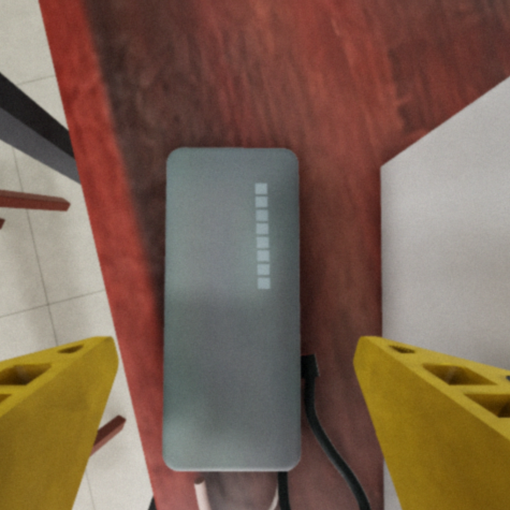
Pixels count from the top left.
* **range to the dark grey power bank at [236, 227] (centimetres):** 14
* **fingertip-to-spot at pixel [149, 175] lateral offset (centimetres):** 5 to the left
* **the spot at pixel [78, 61] lateral side relative to the gripper:** left
* **axial distance tip to the spot at pixel [78, 61] (centimetres):** 13
* **fingertips to the spot at pixel [465, 189] (centimetres):** 11
